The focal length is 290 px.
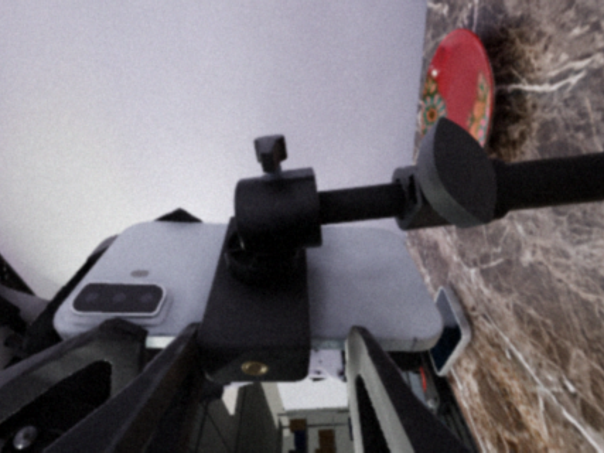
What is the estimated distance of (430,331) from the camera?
0.356 ft

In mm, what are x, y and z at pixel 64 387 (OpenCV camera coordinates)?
(-115, 78, 138)

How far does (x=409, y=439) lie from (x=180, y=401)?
0.212 feet

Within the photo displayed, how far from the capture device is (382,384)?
7.0cm

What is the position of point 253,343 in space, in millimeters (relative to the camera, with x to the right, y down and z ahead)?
(-15, 35, 88)

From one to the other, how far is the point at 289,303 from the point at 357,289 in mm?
37

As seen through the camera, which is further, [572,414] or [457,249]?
[457,249]

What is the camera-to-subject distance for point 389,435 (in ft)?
0.21

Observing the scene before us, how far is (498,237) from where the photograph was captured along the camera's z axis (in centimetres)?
28.8

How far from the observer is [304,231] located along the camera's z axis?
90 millimetres

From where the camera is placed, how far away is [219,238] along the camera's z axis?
0.15m

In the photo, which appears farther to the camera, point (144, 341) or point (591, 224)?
point (591, 224)

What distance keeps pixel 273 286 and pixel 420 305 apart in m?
0.06

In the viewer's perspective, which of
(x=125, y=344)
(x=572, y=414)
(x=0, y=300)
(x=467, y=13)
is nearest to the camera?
(x=125, y=344)

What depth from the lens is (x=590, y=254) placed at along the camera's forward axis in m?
0.19

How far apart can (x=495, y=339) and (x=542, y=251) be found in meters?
0.12

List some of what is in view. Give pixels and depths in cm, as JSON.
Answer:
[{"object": "black phone stand", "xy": [268, 322], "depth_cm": 9.4}]

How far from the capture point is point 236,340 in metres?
0.09
